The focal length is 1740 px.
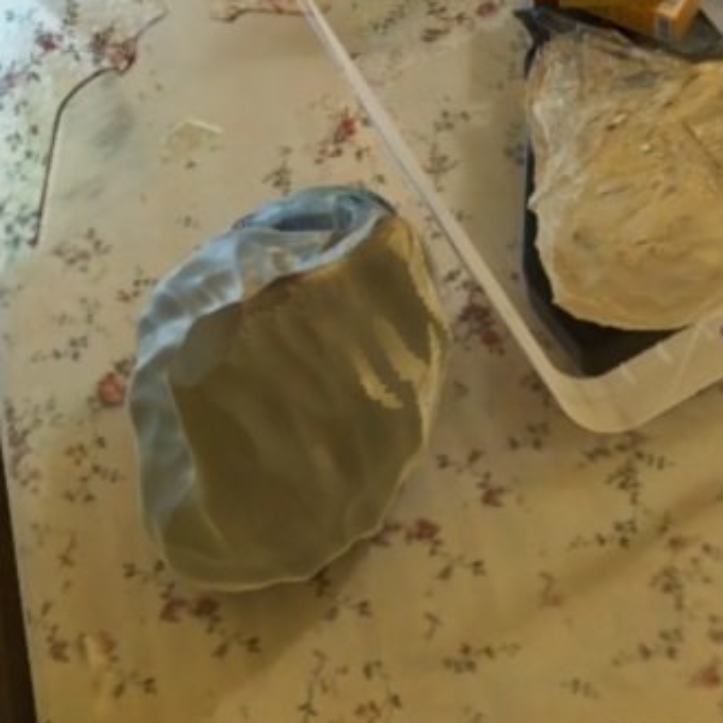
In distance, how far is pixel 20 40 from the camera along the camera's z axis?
1.718 meters

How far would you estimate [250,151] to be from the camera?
162.0 centimetres

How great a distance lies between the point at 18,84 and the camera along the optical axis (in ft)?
5.576

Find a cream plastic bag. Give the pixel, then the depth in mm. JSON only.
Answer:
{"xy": [566, 103], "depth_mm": 1428}

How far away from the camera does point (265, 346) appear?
1123 mm

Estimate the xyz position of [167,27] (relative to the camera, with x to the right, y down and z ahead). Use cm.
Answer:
(-19.1, -32.7, 169.0)

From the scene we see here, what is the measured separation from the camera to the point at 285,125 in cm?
162.7

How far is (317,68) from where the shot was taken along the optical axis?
5.407 feet

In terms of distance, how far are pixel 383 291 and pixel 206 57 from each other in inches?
22.79

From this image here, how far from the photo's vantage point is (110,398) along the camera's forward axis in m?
1.543

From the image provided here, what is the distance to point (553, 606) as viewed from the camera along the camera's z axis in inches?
55.13

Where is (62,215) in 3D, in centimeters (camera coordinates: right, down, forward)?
(-27.9, -13.7, 162.8)

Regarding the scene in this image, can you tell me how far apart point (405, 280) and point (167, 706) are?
0.449 m

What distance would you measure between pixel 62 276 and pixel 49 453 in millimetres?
172

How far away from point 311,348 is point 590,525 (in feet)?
1.260
